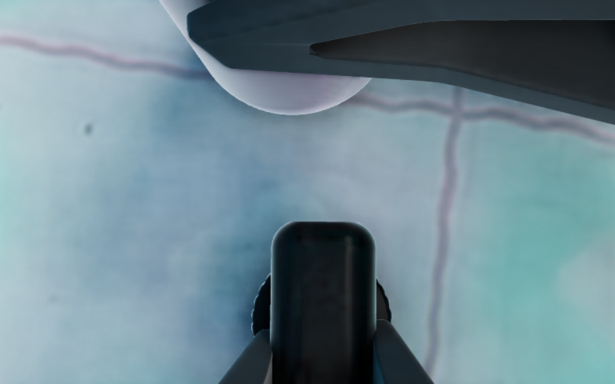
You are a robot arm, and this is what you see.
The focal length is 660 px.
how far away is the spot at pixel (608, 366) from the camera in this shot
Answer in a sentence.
The spot at pixel (608, 366) has a depth from the camera of 14.6 cm.
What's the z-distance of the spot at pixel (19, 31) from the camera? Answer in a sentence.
The distance between the lens and the spot at pixel (19, 31) is 16.3 cm.
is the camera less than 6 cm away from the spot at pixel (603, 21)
no
